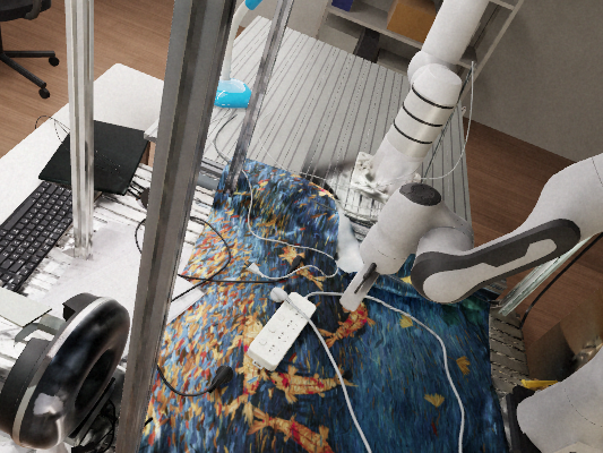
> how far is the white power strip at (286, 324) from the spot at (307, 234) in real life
The distance is about 0.31 m.
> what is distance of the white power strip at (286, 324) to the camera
Roughly 1.10 m.
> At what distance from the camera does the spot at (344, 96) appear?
I'd say 1.92 m.
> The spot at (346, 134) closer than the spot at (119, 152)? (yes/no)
No
